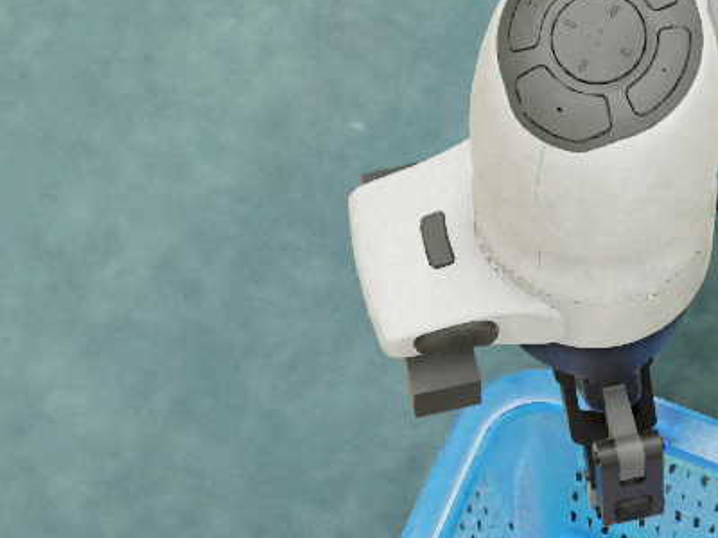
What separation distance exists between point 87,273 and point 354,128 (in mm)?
139

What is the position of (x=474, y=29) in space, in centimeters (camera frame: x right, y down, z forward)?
(5.3, -11.0, 196.4)

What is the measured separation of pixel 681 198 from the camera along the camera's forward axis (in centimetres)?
145.5

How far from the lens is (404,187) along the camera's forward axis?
1556 millimetres

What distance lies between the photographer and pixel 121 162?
1947 millimetres

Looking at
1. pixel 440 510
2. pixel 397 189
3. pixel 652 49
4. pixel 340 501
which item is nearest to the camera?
pixel 652 49

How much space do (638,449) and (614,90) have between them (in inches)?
9.29

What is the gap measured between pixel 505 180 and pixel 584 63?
0.06 meters

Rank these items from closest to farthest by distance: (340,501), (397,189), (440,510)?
(397,189), (440,510), (340,501)

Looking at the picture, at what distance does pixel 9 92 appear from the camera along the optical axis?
6.439 ft

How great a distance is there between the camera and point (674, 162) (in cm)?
142.8

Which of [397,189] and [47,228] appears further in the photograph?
[47,228]

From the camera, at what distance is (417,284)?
5.061 feet

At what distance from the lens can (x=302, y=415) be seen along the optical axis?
1896 mm

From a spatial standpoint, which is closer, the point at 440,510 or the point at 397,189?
the point at 397,189

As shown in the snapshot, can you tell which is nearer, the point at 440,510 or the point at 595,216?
the point at 595,216

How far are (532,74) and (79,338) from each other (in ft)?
1.78

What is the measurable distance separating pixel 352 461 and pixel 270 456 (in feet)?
0.12

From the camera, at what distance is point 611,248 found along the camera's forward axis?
146.9cm

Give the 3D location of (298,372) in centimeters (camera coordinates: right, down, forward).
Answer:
(-2.7, 4.6, 190.4)

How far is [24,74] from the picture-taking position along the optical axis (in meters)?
1.97

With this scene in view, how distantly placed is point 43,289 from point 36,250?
0.02 m

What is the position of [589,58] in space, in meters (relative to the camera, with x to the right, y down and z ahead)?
(0.076, -0.070, 1.412)
